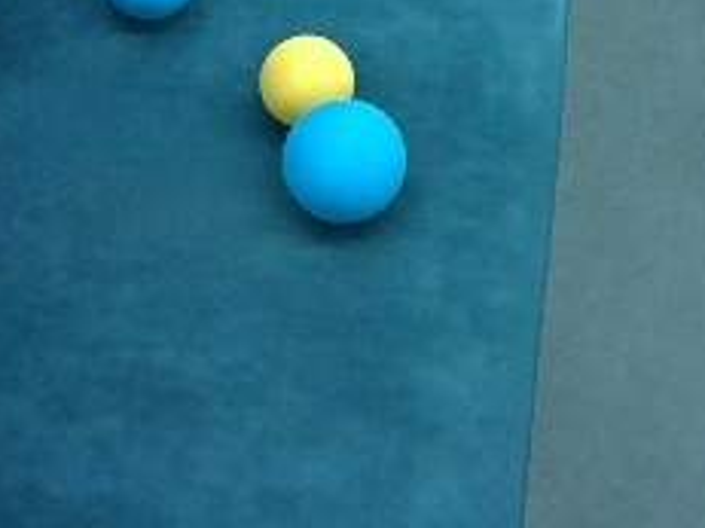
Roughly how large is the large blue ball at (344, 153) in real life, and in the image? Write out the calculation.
Physical size ~ 6.1 cm
Edge pixels: (344, 100), (344, 222)
Size in the image = 222 - 100 = 122 px
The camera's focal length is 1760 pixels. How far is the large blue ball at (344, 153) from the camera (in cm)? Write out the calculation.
Distance from the camera = focal length * physical size / size in the image = 1760 * 6.1 / 122 = 88.0 cm
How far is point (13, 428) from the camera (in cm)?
84.4
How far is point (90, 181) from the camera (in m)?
0.920
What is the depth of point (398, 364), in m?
0.875
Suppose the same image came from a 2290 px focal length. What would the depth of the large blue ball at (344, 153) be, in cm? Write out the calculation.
Distance from the camera = focal length * physical size / size in the image = 2290 * 6.1 / 122 = 114.5 cm
